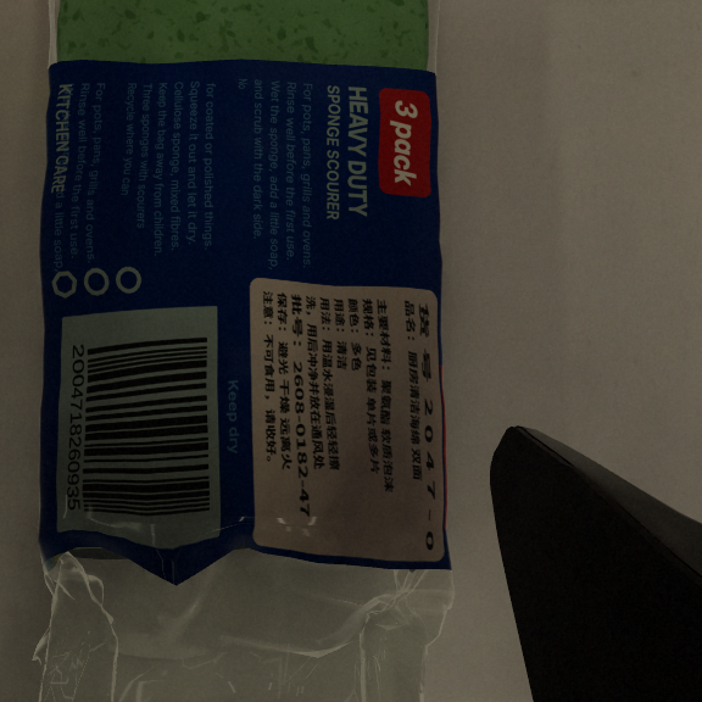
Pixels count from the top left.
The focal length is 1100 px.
left or right from the fingertips to pixel (528, 32)	right
left or right from the fingertips to pixel (648, 480)	right
jaw tips to pixel (648, 480) forward along the tool axis	5.1 cm
pixel (528, 32) approach-axis distance ahead of gripper	14.9 cm
